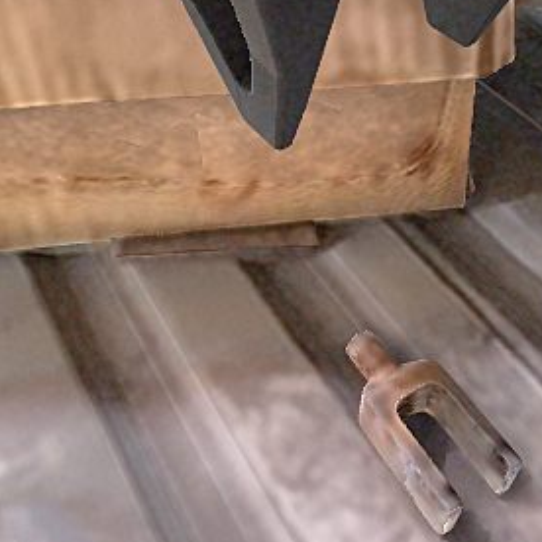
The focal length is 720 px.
Between the u-shaped metal fork at pixel [395, 440] and the surface at [226, 340], the lens is nearest to the u-shaped metal fork at pixel [395, 440].
The surface at [291, 521] sits 27 cm from the camera.
The scene depth at the surface at [340, 350] is 31 cm.
The distance from the u-shaped metal fork at pixel [395, 440] to the surface at [87, 301] is 15 cm.
From where the picture was taken, the surface at [144, 262] is about 33 cm away.
